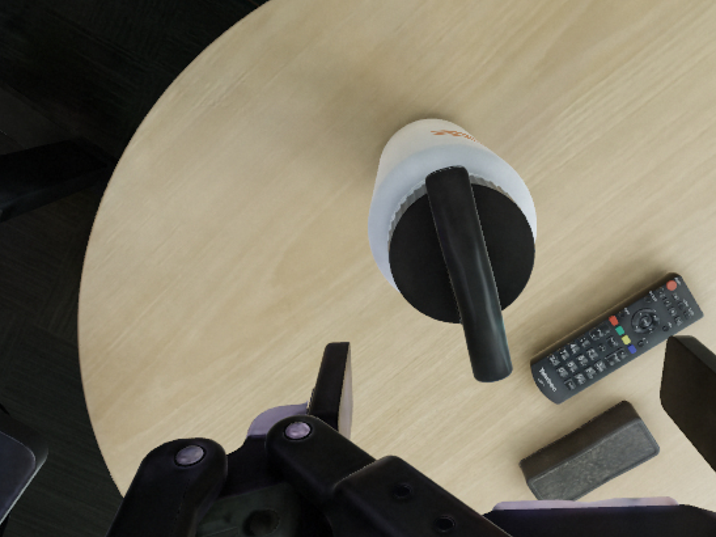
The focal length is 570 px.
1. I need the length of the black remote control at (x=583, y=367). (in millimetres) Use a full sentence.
At full length, the black remote control at (x=583, y=367) measures close to 158 mm.
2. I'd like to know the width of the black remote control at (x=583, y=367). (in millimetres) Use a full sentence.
The real-world width of the black remote control at (x=583, y=367) is close to 51 mm.
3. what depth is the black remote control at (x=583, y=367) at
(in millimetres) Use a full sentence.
From where the picture was taken, the black remote control at (x=583, y=367) is about 518 mm away.
